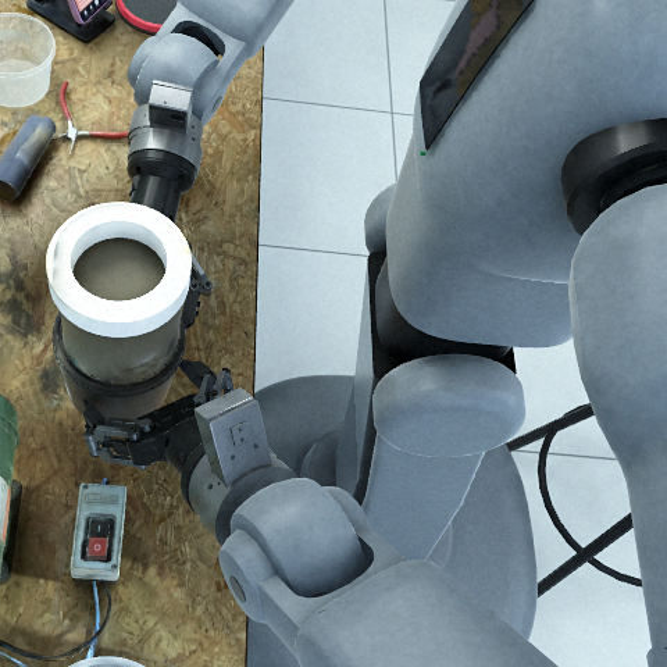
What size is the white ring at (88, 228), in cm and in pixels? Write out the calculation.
Physical span ≈ 11.3 cm
Edge pixels: (46, 269), (190, 269)
Apparent span = 190 − 46 = 144 px
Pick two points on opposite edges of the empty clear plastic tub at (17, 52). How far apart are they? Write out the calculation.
Physical span ≈ 11.8 cm
Edge pixels: (10, 12), (10, 106)
Apparent span = 106 − 12 = 94 px
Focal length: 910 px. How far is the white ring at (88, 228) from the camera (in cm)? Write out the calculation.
Distance from the camera = focal length × physical span ÷ apparent span = 910 × 11.3 ÷ 144 = 71.4 cm
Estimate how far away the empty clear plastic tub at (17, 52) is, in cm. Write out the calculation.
Distance from the camera = focal length × physical span ÷ apparent span = 910 × 11.8 ÷ 94 = 114.2 cm
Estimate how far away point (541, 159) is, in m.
0.568
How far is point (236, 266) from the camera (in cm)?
108.0
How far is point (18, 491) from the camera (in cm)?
91.2
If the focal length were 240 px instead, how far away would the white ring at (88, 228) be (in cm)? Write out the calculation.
Distance from the camera = focal length × physical span ÷ apparent span = 240 × 11.3 ÷ 144 = 18.8 cm
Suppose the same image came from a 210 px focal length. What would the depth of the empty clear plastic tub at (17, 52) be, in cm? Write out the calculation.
Distance from the camera = focal length × physical span ÷ apparent span = 210 × 11.8 ÷ 94 = 26.4 cm
